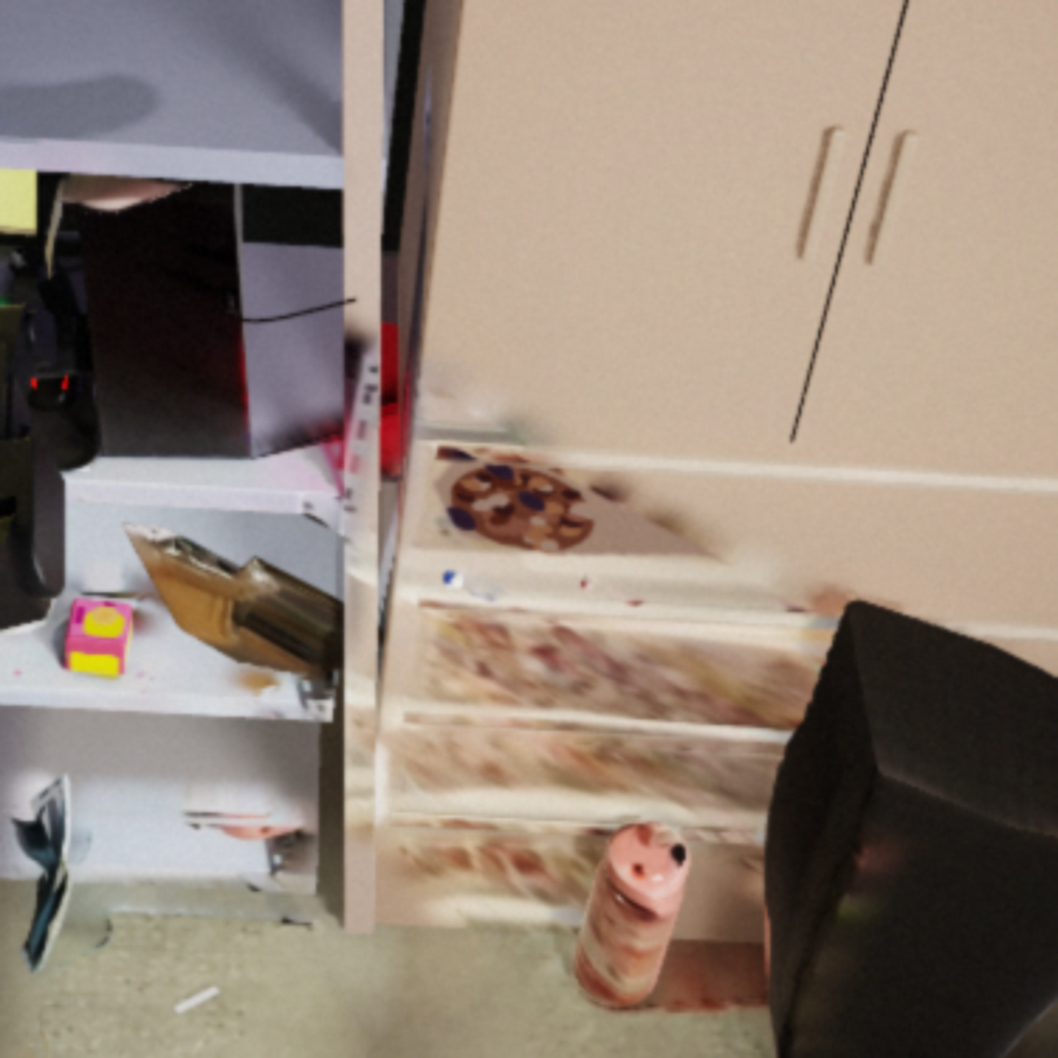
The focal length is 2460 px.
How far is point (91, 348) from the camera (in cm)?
260.9
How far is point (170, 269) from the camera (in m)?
2.529
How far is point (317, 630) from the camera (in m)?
2.888
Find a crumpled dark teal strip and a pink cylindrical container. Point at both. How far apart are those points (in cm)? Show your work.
Crumpled dark teal strip: pixel (52, 909), depth ≈ 312.7 cm
Pink cylindrical container: pixel (627, 895), depth ≈ 302.6 cm
Difference in the image plane ≈ 72.0 cm
Depth difference = 312.7 - 302.6 = 10.1 cm
Total distance = √(difference in the image plane² + depth difference²) = √(72.0² + 10.1²) = 72.7 cm
